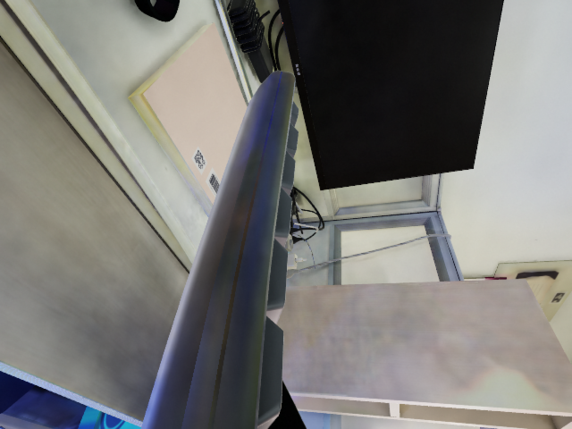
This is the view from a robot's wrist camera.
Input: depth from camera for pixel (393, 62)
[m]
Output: Close to 0.495 m.
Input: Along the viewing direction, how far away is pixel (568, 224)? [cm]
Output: Somewhere near 86.3 cm.
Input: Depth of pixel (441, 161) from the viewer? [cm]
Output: Pixel (441, 161) sits about 60.7 cm away.
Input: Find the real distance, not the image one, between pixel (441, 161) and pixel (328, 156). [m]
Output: It's about 0.233 m.
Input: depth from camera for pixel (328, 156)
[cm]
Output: Roughly 62.8 cm.
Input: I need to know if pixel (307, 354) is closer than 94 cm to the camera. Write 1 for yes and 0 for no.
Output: 1
